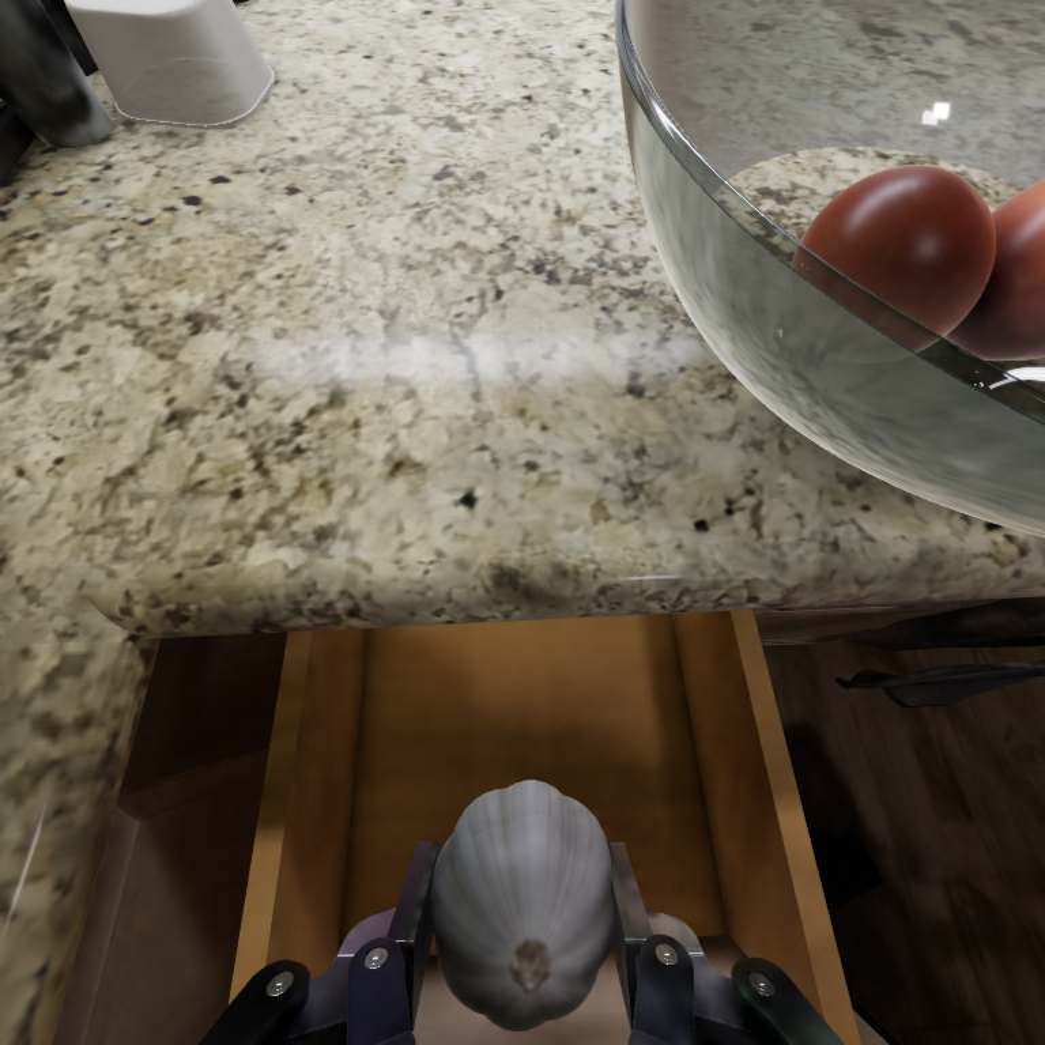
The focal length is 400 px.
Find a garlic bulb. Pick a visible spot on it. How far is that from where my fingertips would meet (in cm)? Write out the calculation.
Where the fingertips would meet: at (522, 861), depth ≈ 14.2 cm
Garlic bulb: at (547, 897), depth ≈ 11.0 cm
Forward = object depth − fingertip depth = 11.0 − 14.2 = -3.2 cm
Right of the fingertips ≈ 0.7 cm
Down from the fingertips ≈ -1.7 cm
Straight-line distance = √(forward² + right² + down²) = √((-3.2)² + 0.7² + (-1.7)²) = 3.7 cm
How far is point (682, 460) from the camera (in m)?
0.173
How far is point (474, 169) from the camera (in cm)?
24.4
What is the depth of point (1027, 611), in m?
0.303
